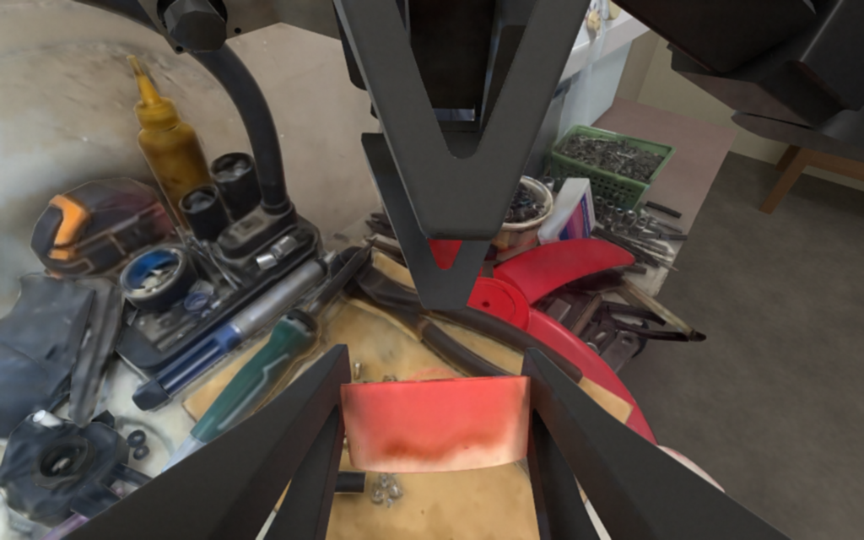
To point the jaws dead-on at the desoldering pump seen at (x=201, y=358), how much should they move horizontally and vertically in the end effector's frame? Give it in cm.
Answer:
16.9 cm left / 13.5 cm down
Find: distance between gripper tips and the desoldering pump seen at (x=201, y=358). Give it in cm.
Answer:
25.9 cm
